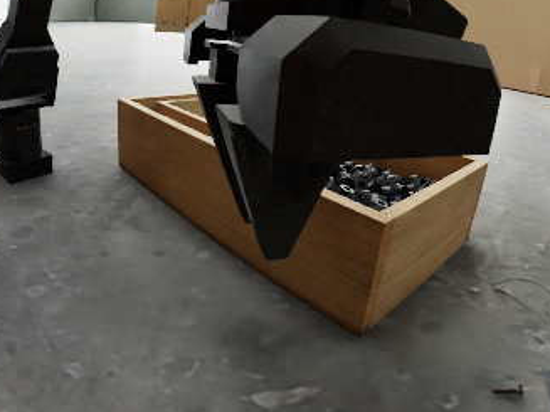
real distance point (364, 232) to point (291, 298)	9 centimetres
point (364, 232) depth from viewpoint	22 centimetres
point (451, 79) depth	8 centimetres
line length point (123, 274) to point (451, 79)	27 centimetres
